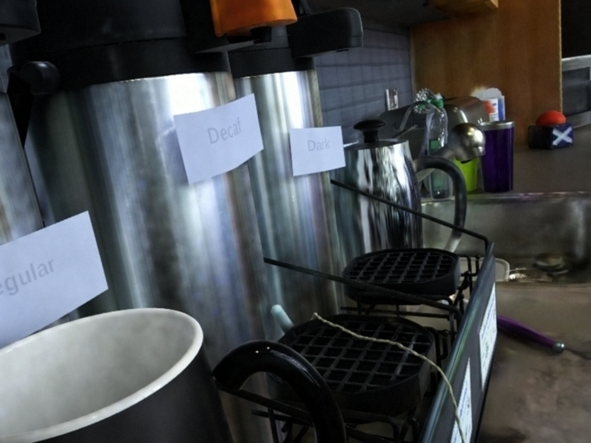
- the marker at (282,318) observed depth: 39.4cm
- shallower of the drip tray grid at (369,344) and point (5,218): Point (5,218)
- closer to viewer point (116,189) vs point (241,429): Point (116,189)
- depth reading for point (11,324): 21.5cm
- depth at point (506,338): 56.6cm
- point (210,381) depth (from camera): 17.2cm
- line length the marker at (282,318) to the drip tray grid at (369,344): 7.0cm
